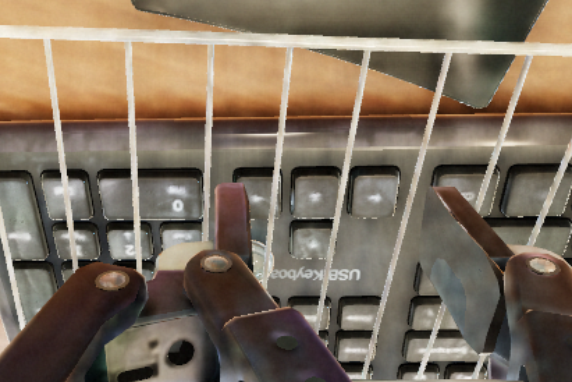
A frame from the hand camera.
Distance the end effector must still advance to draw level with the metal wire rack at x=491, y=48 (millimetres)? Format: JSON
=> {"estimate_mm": 8}
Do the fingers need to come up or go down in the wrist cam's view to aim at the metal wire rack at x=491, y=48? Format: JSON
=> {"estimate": "up"}
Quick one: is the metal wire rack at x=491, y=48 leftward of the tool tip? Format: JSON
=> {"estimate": false}
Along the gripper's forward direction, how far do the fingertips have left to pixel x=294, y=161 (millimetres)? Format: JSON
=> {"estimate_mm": 48}
